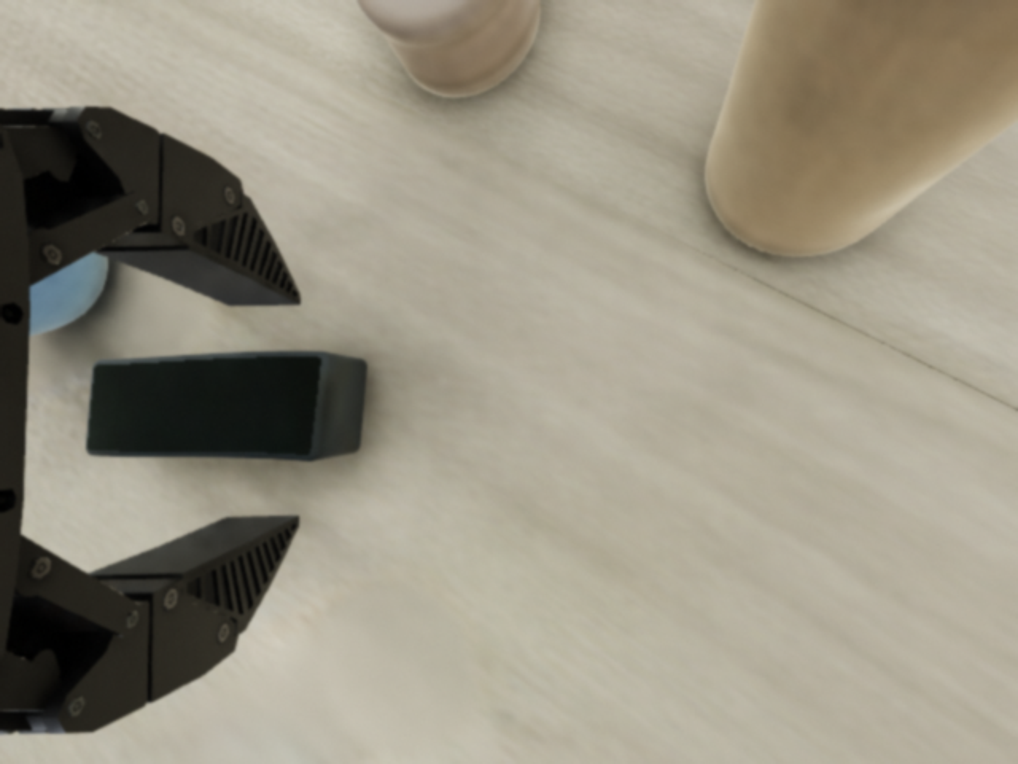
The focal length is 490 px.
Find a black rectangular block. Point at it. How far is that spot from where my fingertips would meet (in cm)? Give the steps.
Where the fingertips would meet: pixel (278, 409), depth ~ 19.7 cm
Black rectangular block: pixel (174, 389), depth ~ 20.1 cm
Forward = object depth - fingertip depth = 20.1 - 19.7 = 0.4 cm
Right of the fingertips ~ -4.4 cm
Down from the fingertips ~ -0.8 cm
Straight-line distance = sqrt(forward**2 + right**2 + down**2) = sqrt(0.4**2 + (-4.4)**2 + (-0.8)**2) = 4.5 cm
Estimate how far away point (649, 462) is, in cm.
18.5
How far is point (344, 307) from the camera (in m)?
0.221
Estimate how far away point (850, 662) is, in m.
0.166
